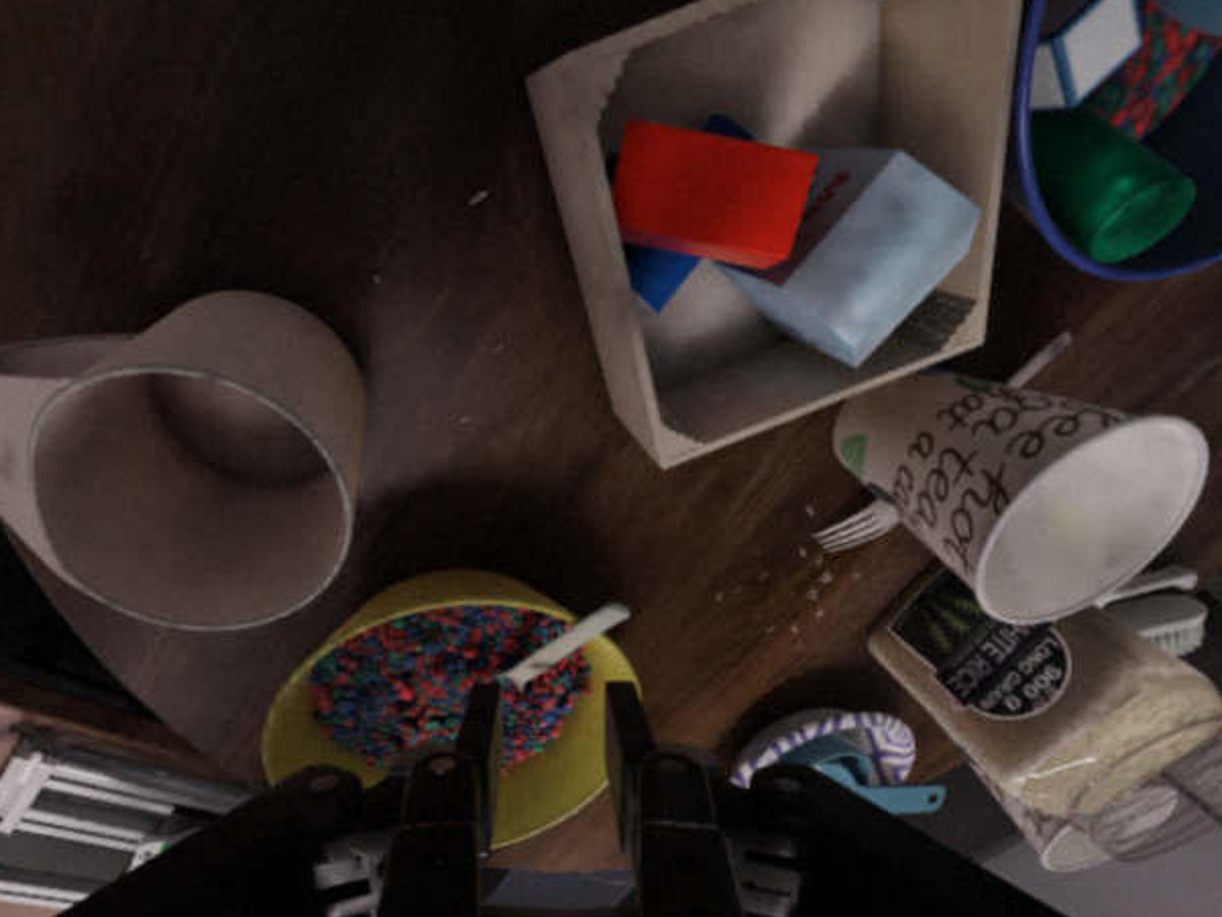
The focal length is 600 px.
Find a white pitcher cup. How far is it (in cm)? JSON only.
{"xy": [133, 433], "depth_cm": 21.0}
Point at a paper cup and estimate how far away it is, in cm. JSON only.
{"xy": [986, 492], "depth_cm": 21.9}
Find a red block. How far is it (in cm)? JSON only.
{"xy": [669, 166], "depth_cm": 18.1}
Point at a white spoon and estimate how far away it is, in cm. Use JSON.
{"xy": [544, 661], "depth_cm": 27.9}
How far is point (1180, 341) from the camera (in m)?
0.328
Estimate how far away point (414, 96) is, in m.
0.205
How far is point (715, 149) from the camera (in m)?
0.179
